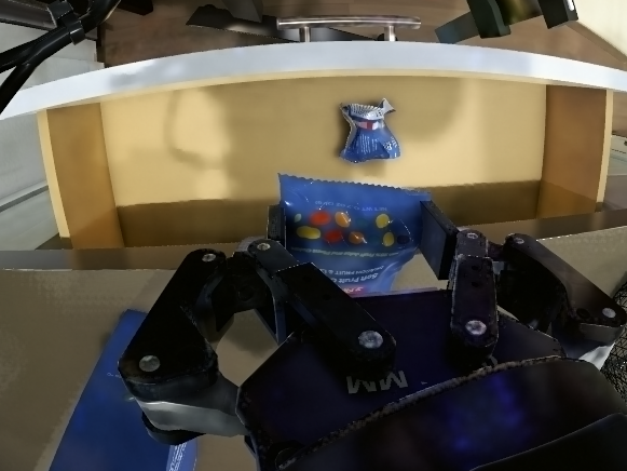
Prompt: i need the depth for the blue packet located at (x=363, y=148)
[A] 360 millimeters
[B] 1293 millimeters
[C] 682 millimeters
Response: [A]

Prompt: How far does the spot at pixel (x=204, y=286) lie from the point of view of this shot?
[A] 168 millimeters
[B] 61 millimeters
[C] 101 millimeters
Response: [C]

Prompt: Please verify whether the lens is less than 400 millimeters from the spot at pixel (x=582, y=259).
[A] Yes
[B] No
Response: [A]

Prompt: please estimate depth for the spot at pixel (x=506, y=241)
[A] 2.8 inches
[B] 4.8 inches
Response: [B]

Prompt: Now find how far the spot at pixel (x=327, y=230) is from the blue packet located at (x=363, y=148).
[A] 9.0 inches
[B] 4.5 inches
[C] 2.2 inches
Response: [A]

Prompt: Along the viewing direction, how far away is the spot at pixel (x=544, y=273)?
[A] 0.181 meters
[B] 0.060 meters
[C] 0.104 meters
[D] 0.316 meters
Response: [C]

